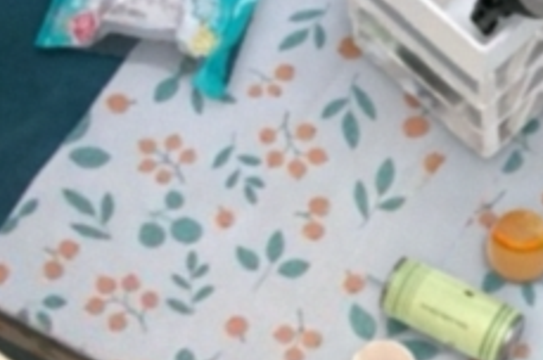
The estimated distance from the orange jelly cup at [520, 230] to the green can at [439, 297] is 0.1 m.
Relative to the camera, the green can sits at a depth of 2.4 m.
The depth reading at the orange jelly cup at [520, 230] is 2.4 m.
